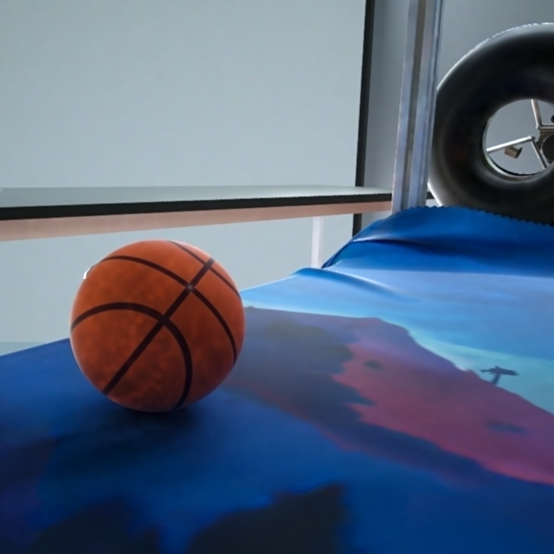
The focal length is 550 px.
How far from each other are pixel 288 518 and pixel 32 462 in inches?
3.11

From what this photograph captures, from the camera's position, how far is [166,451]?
6.76 inches

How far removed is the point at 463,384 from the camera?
236 mm

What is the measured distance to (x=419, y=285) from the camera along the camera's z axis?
44.2 cm

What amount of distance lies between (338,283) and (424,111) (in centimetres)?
24.3

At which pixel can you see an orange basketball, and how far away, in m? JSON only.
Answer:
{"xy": [143, 300], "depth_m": 0.170}

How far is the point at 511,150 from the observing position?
3.078 ft

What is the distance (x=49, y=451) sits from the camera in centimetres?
17.0

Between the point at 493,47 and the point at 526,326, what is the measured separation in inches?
16.88

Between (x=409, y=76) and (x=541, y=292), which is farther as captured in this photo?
(x=409, y=76)

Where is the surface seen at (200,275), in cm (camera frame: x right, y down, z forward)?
(-2.5, 0.0, 18.0)

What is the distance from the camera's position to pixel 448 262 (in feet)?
1.707

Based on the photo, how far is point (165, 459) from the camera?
0.548ft

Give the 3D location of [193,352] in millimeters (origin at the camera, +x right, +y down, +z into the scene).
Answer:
(-26, 24, 173)

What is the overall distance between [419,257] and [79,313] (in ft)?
1.327

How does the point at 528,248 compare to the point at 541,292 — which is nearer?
the point at 541,292

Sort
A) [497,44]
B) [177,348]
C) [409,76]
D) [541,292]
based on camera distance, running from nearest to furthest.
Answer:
1. [177,348]
2. [541,292]
3. [409,76]
4. [497,44]

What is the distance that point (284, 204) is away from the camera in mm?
1588
